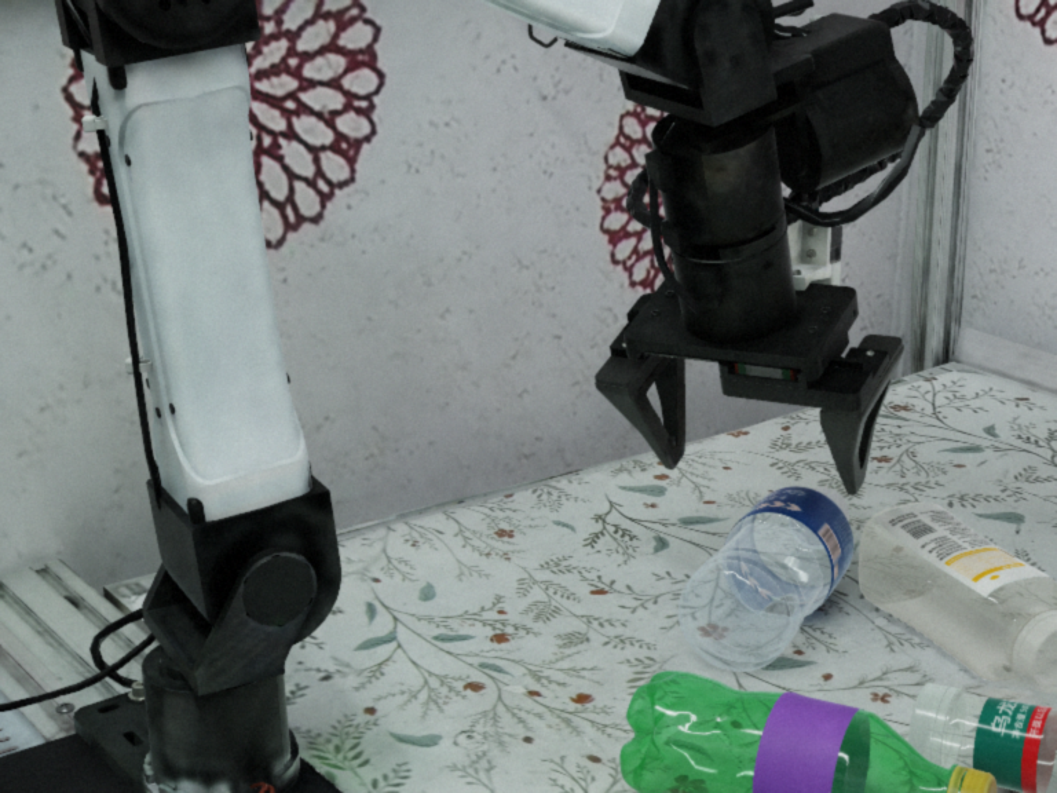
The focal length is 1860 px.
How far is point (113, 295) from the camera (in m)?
1.106
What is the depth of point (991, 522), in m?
1.156
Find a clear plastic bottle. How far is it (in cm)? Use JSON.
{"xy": [757, 609], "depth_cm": 94.9}
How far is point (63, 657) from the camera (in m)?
1.010
